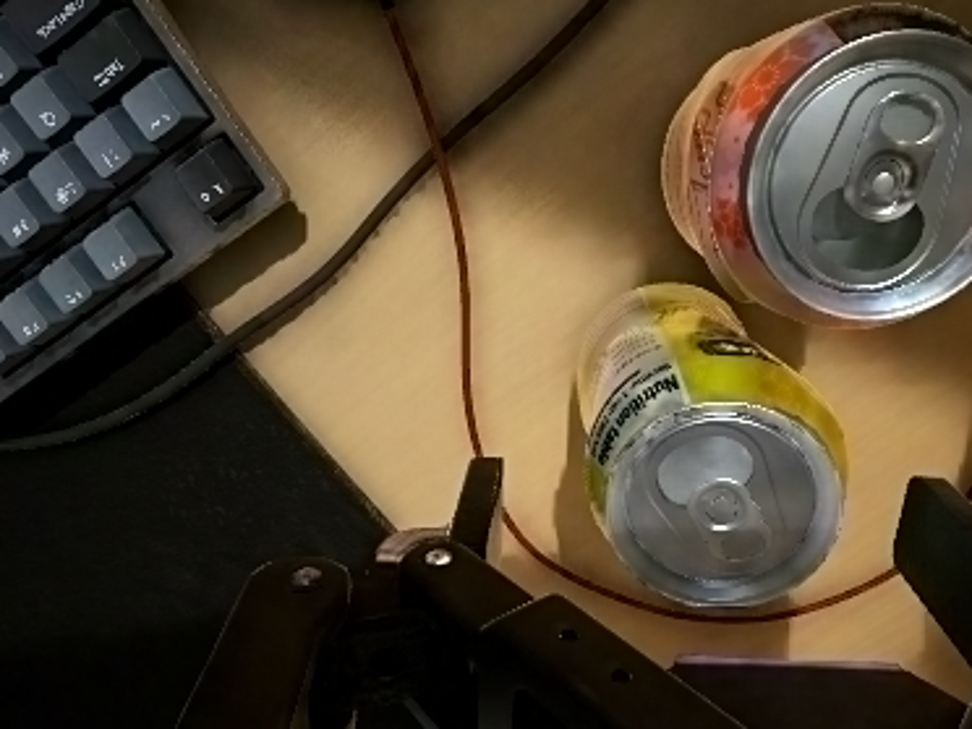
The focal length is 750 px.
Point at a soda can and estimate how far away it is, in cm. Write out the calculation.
Location: (928, 145)
Edge pixels: (791, 27), (913, 315)
Apparent span = sqrt((913 - 791)^2 + (315 - 27)^2) = 313 px
True span: about 6.2 cm
Depth = focal length * true span / apparent span = 750 * 6.2 / 313 = 14.9 cm
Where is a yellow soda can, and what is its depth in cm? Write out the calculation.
Location: (732, 453)
Edge pixels: (609, 540), (786, 363)
Apparent span = sqrt((786 - 609)^2 + (540 - 363)^2) = 250 px
True span: about 5.9 cm
Depth = focal length * true span / apparent span = 750 * 5.9 / 250 = 17.7 cm
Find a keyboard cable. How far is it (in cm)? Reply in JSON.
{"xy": [165, 393], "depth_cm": 27.7}
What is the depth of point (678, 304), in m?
0.232
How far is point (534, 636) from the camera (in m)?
0.091
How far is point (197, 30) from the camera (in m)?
0.246
